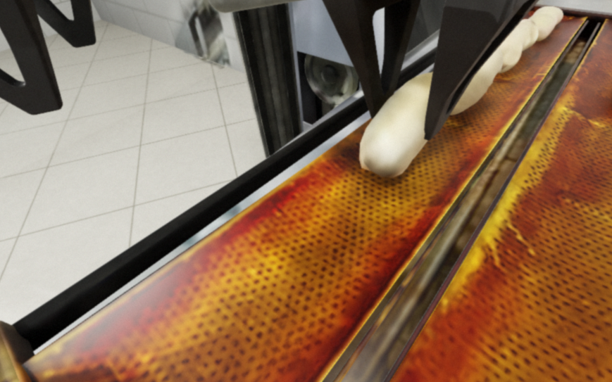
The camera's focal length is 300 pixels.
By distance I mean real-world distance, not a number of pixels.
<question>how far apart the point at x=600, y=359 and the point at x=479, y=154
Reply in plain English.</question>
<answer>Straight-line distance, the point at x=600, y=359 to the point at x=479, y=154: 125 mm.</answer>
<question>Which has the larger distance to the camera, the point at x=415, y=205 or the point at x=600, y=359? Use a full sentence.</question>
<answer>Of the point at x=415, y=205 and the point at x=600, y=359, the camera is farther from the point at x=415, y=205.</answer>
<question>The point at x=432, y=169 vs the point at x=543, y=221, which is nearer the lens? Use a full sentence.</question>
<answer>Depth-wise, of the point at x=432, y=169 and the point at x=543, y=221, the nearer is the point at x=543, y=221.</answer>
